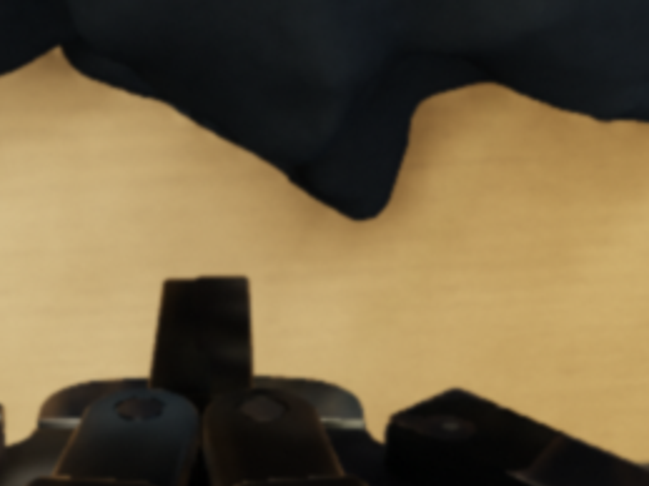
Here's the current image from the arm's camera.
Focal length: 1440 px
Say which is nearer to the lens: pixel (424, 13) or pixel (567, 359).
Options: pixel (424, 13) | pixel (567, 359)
pixel (424, 13)
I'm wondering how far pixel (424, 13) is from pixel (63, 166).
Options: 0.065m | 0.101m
0.101m
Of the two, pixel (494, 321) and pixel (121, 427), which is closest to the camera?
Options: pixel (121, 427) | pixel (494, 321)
pixel (121, 427)
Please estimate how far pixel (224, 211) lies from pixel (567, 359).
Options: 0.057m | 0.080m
0.080m
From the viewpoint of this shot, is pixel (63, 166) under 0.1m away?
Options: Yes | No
No
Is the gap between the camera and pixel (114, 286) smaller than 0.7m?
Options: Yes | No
Yes
